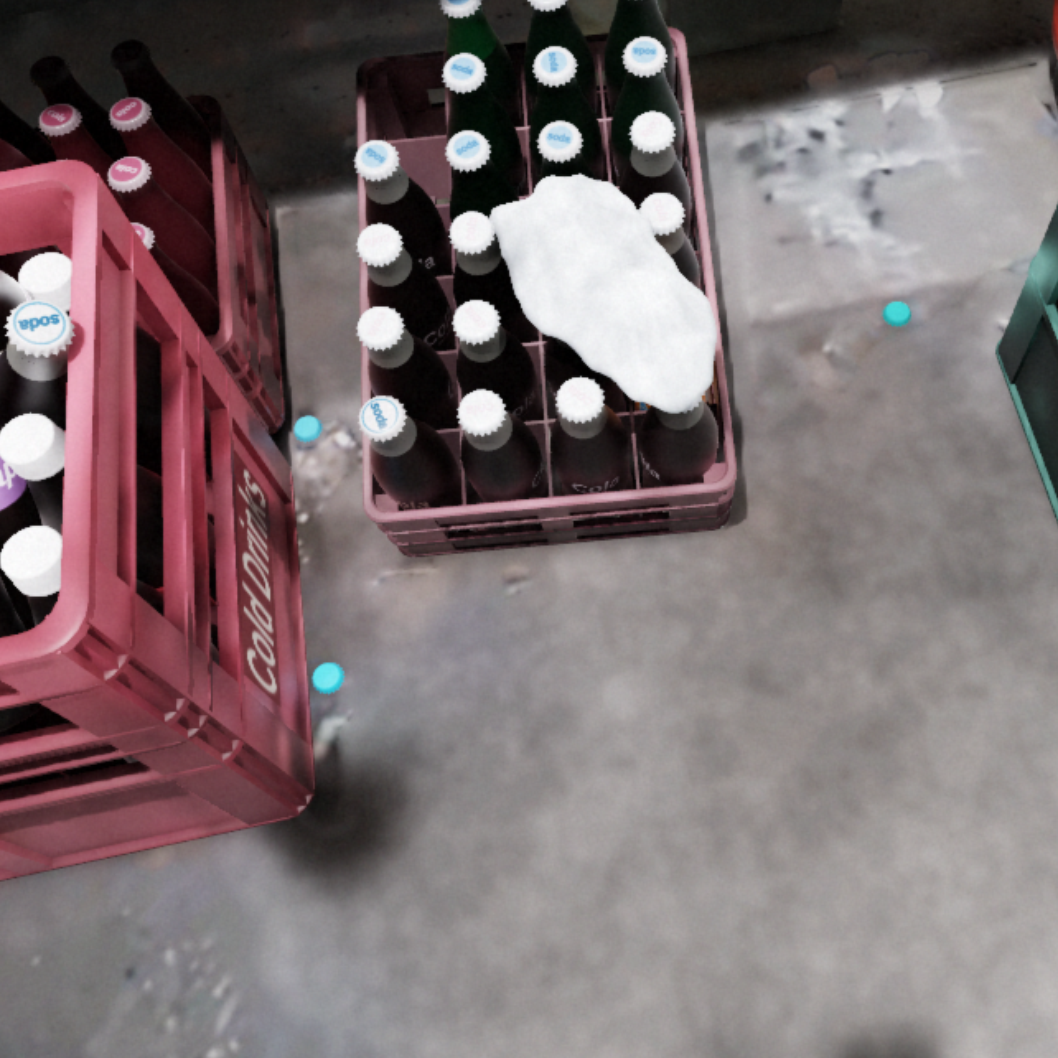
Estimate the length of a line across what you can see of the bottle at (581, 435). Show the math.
Real size: about 5.1 cm
Edge pixels: (550, 438), (626, 431)
Size in the image = sqrt((626 - 550)^2 + (438 - 431)^2) = 76 px
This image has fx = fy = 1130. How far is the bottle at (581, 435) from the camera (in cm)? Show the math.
Depth = focal length * real size / size in the image = 1130 * 5.1 / 76 = 75.8 cm
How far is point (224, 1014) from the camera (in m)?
0.743
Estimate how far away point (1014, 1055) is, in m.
0.699
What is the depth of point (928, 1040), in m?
0.706
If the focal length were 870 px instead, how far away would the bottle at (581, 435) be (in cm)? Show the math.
Depth = focal length * real size / size in the image = 870 * 5.1 / 76 = 58.4 cm
